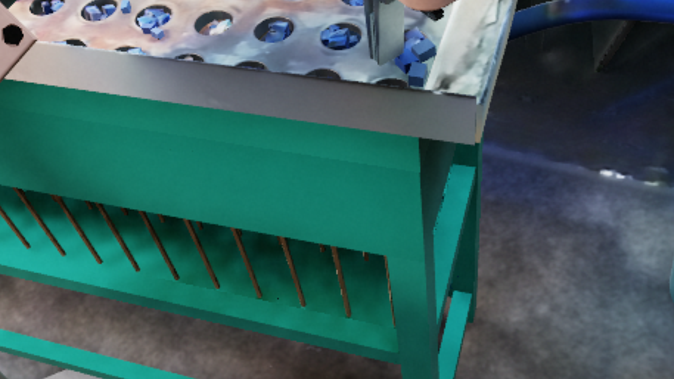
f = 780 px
Say the depth of the blue pipe at pixel (633,3). [centimetres] A rough figure will do. -> 64 cm.
How much farther than point (322,286) is point (670,211) from the camera, in centimetres? A rough figure will do. -> 51 cm.
depth of point (39,130)
[centimetres] A rough figure will do. -> 74 cm.
Which is further into the scene, point (323,189) or point (216,263)? -> Point (216,263).
Distance of point (559,364) from the lens, in centimetres? A rough figure will do. -> 132 cm.
does point (668,182) sit further than 70 cm away from the lens
Yes or no? -> Yes.
The blue pipe at pixel (633,3) to point (559,364), how far, in centimetres? A rough figure will do. -> 83 cm.
